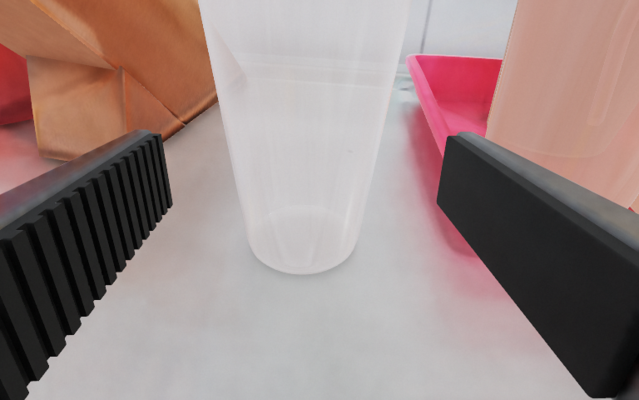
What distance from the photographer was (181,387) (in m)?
0.127

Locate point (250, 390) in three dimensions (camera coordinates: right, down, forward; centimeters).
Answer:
(-2.4, 6.6, 12.6)

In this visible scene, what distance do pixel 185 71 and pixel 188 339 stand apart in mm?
221

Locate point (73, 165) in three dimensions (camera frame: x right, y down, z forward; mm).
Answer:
(-46, -6, 68)

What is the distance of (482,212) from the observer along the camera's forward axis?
0.256 feet

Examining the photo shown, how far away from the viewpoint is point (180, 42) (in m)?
0.274

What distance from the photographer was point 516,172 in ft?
0.233

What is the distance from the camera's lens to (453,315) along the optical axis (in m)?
0.156

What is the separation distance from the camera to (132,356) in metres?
0.135

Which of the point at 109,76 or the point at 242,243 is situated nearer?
the point at 242,243

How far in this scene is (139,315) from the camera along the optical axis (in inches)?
5.90

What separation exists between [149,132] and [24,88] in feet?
0.925

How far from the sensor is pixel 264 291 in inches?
6.41

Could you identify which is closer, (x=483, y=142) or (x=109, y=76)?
(x=483, y=142)

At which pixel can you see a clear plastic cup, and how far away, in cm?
(284,125), 12.1 cm

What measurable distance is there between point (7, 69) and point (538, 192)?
361 millimetres

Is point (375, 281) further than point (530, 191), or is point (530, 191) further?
point (375, 281)

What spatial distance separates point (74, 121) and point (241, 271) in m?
0.164
